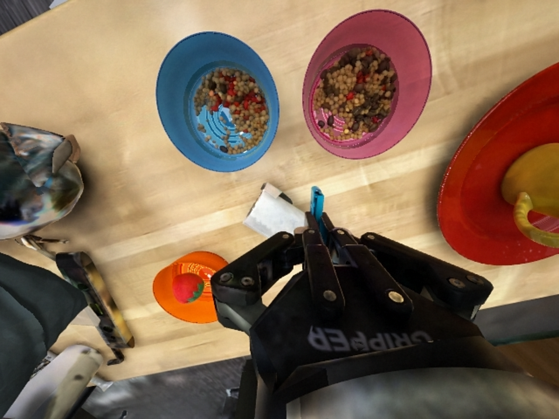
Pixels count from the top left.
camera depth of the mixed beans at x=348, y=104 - 20.3 cm
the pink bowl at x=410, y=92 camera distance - 18.2 cm
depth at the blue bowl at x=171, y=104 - 18.6 cm
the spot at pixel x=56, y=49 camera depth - 19.5 cm
